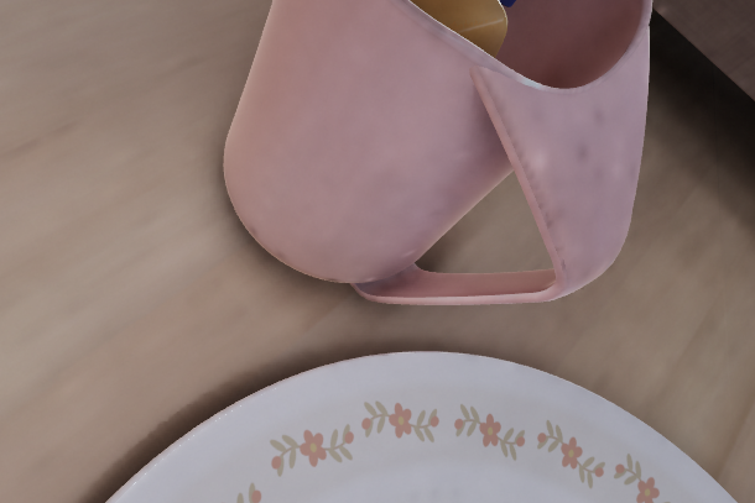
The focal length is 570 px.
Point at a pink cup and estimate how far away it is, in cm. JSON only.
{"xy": [354, 188], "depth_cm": 14.0}
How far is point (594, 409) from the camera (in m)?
0.18
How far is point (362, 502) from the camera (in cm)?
15.2
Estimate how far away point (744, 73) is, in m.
0.24
